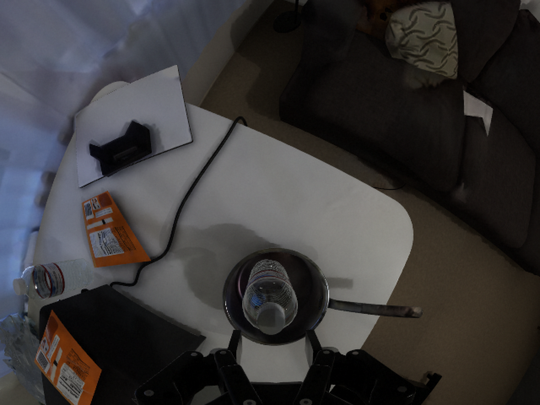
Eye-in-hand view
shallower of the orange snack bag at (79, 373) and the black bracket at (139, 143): The orange snack bag.
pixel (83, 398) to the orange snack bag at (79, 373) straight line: 2.0 inches.
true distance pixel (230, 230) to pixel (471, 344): 77.3 inches.
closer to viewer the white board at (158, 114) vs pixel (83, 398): Pixel (83, 398).
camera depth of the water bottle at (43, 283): 9.9 inches.
